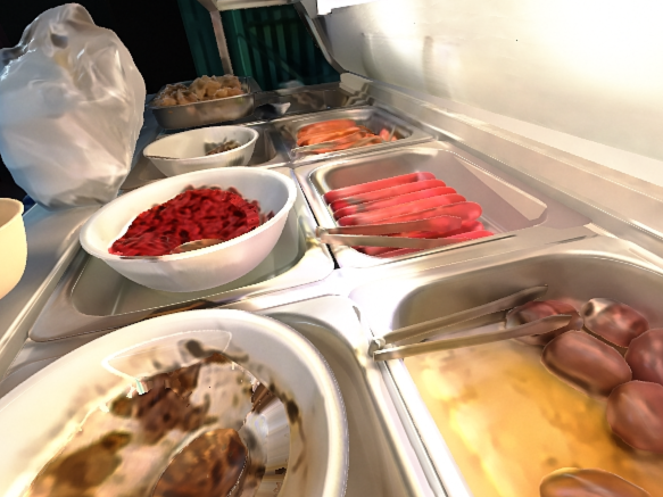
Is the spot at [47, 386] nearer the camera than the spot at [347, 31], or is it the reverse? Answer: the spot at [47, 386]
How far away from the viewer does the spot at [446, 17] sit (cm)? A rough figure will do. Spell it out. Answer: forty-one centimetres
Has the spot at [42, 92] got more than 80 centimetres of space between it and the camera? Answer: nope
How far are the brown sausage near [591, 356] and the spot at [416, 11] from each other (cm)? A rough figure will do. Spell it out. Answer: forty-four centimetres
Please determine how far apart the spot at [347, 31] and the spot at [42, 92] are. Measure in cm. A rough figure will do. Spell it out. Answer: sixty-one centimetres
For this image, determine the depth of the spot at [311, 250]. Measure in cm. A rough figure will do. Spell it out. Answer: thirty-six centimetres
